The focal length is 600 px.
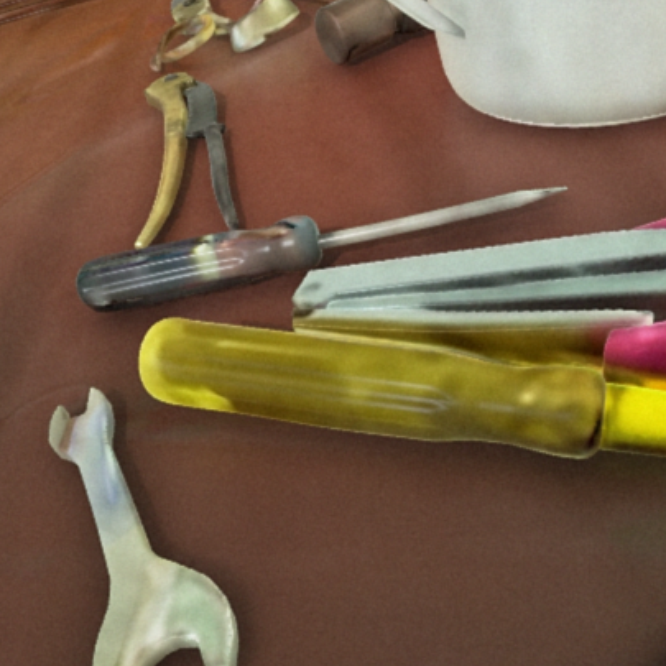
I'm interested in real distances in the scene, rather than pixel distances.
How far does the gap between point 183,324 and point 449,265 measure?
6.1cm

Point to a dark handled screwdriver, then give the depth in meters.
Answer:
(127,273), 0.171 meters

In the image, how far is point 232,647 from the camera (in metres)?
0.101

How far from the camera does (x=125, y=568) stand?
0.380 feet

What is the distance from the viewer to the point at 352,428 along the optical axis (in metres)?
0.121

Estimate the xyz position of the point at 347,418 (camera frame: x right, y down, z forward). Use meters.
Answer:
(0.003, 0.017, 0.120)

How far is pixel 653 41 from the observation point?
167mm

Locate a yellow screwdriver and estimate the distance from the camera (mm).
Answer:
(385, 375), 115 mm

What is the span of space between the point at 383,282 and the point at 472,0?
0.359 feet

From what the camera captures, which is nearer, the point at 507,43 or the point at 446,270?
the point at 446,270

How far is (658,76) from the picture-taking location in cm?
17.5

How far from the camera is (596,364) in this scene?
0.117m

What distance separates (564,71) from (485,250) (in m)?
0.087

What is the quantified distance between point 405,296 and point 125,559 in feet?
0.250

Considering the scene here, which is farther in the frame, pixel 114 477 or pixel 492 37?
pixel 492 37

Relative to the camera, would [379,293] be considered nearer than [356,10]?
Yes

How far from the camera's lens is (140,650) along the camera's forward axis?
0.339 ft

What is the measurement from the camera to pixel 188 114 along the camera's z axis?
0.906 ft

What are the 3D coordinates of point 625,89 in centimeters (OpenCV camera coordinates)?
(9.1, -7.6, 17.9)
